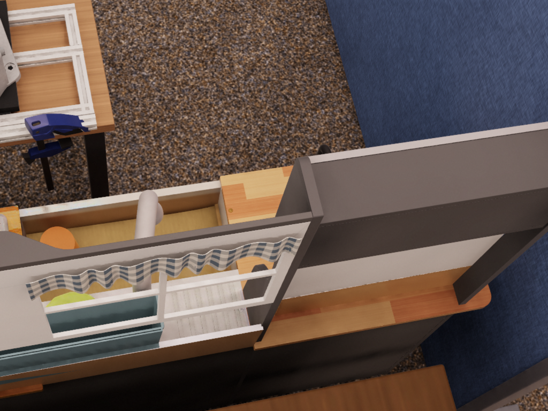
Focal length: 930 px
| depth of the rectangular panel at x=322, y=157 (m) | 1.0 |
| viewer distance to the faucet at x=148, y=213 (m) | 1.2 |
| closest to lens, the surface at x=17, y=66 or the surface at x=296, y=260 | surface at x=296, y=260 |
| estimated depth of the surface at x=439, y=273 (m) | 1.4 |
| more distant: the surface at x=437, y=370 or the surface at x=103, y=155 | surface at x=103, y=155 |
| depth of the surface at x=246, y=278 (m) | 1.1 |
